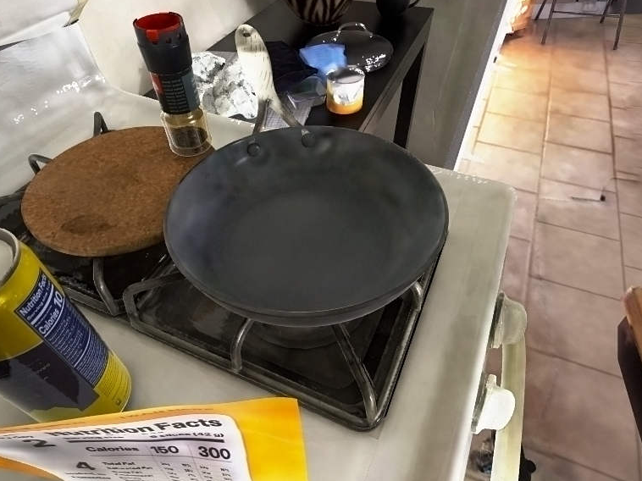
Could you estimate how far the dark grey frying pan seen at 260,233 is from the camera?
about 33.9 cm
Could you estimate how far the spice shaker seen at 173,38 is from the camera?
about 32.8 cm
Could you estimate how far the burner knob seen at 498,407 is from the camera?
about 33.5 cm
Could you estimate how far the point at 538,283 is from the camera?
about 148.4 cm
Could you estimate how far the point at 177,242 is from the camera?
about 29.1 cm
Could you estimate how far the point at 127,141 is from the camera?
about 42.6 cm
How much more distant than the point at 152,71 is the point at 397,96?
about 141.3 cm
